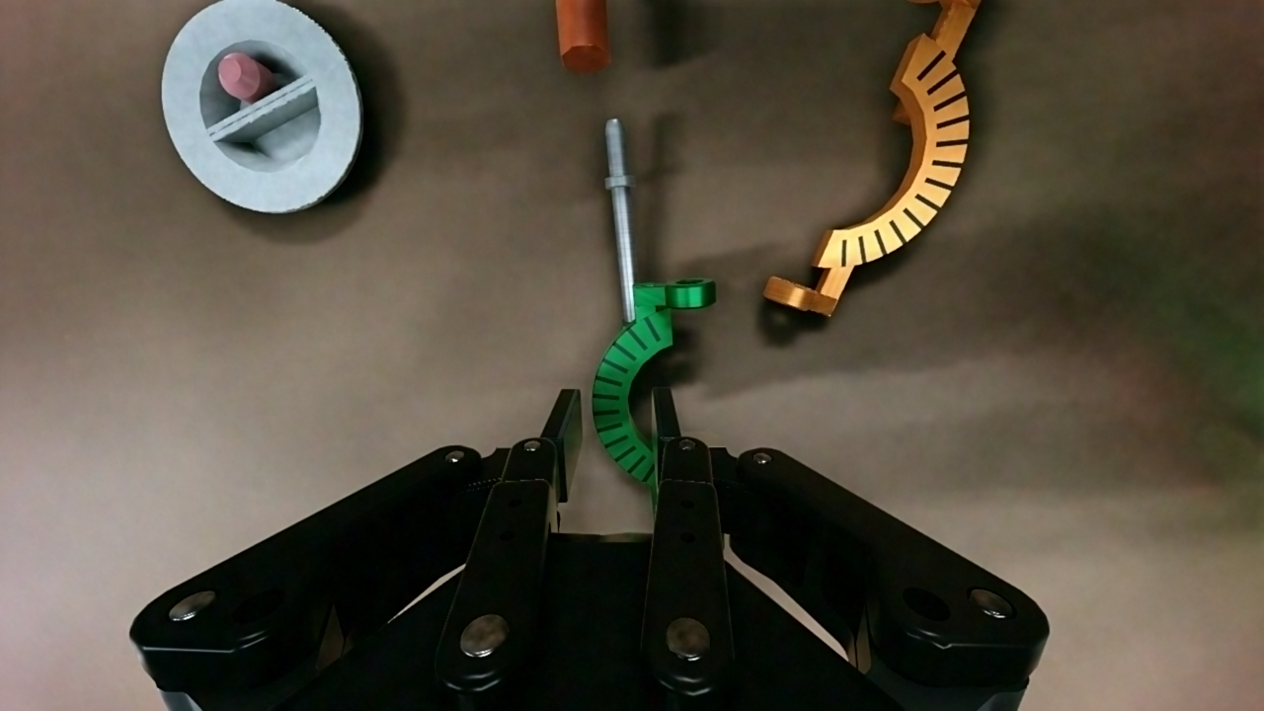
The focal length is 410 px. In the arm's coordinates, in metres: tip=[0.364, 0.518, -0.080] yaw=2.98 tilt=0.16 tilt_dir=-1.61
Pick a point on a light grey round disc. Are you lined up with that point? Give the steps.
Light grey round disc: at (324, 109)
Spot straight below the gripper: (617, 411)
Offset right in the picture ≈ -0.108 m
Offset up in the picture ≈ 0.112 m
Picture right, in the arm's axes = (cos(yaw), sin(yaw)) = (cos(2.98), sin(2.98)) = (-0.987, 0.161)
Picture up, in the arm's axes = (-sin(yaw), cos(yaw)) = (-0.161, -0.987)
Move = offset right × picture right + offset up × picture up = -0.108 × (-0.987, 0.161) + 0.112 × (-0.161, -0.987) = (0.089, -0.128) m
New position = tip + move = (0.364, 0.518) + (0.089, -0.128) = (0.453, 0.390) m
Length of the move = √(0.089² + (-0.128)²) = 0.156 m
Lined up (within 0.02 m)? 0.156 ≥ 0.02, so no
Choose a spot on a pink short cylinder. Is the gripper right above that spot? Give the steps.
Pink short cylinder: at (243, 78)
Spot straight below the gripper: (617, 411)
Offset right in the picture ≈ -0.132 m
Offset up in the picture ≈ 0.120 m
Picture right, in the arm's axes = (cos(yaw), sin(yaw)) = (cos(2.98), sin(2.98)) = (-0.987, 0.161)
Picture up, in the arm's axes = (-sin(yaw), cos(yaw)) = (-0.161, -0.987)
Move = offset right × picture right + offset up × picture up = -0.132 × (-0.987, 0.161) + 0.120 × (-0.161, -0.987) = (0.111, -0.140) m
New position = tip + move = (0.364, 0.518) + (0.111, -0.140) = (0.475, 0.378) m
Length of the move = √(0.111² + (-0.140)²) = 0.179 m
Lined up (within 0.02 m)? 0.179 ≥ 0.02, so no
